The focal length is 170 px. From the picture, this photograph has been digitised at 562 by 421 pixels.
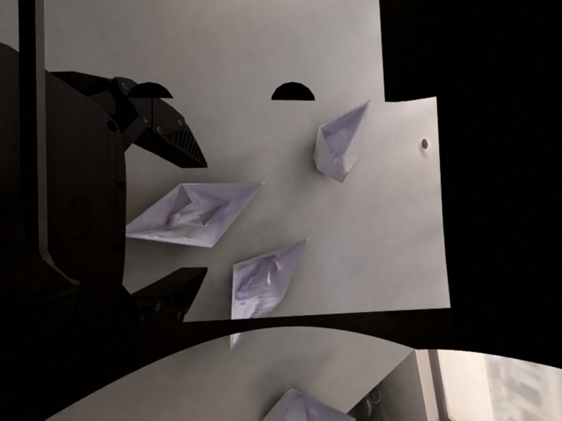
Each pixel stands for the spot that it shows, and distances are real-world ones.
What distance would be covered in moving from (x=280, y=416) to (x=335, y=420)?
10.1 centimetres

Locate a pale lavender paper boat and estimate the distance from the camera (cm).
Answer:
(164, 222), 22.5 cm

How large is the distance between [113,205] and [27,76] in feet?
0.19

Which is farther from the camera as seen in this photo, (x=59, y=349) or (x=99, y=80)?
(x=99, y=80)

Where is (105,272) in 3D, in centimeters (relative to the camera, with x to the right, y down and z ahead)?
(-6.3, 2.2, 6.1)

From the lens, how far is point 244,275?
0.27 meters

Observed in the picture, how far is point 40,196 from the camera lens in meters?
0.02

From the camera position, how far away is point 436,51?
0.052ft

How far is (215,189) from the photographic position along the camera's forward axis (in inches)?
9.23

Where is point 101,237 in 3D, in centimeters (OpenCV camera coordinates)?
(-6.3, 0.9, 6.0)

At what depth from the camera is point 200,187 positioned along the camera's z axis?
0.23m

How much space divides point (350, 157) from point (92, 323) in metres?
0.37

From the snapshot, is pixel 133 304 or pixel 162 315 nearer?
pixel 133 304

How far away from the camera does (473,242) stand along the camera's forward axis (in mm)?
13

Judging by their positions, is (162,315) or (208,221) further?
(208,221)

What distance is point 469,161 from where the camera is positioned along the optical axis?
0.54 inches

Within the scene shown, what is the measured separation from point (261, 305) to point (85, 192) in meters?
0.26

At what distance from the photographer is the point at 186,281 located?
0.14 meters
